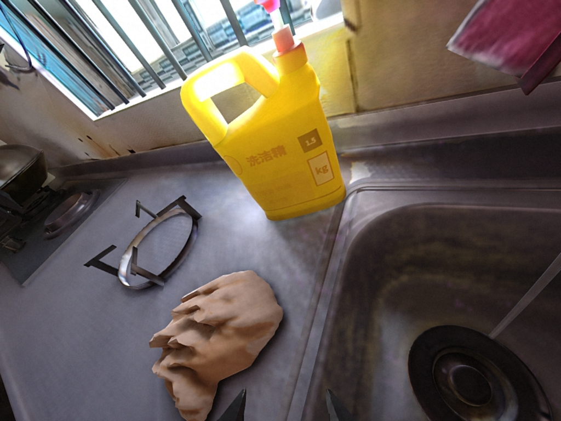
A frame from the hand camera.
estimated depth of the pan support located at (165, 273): 38.5 centimetres
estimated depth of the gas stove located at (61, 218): 71.3 centimetres
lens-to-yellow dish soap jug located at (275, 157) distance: 26.6 centimetres
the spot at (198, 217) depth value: 45.5 centimetres
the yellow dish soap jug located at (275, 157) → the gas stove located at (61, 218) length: 85.8 centimetres
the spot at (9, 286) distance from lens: 64.3 centimetres
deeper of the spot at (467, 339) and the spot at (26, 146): the spot at (26, 146)
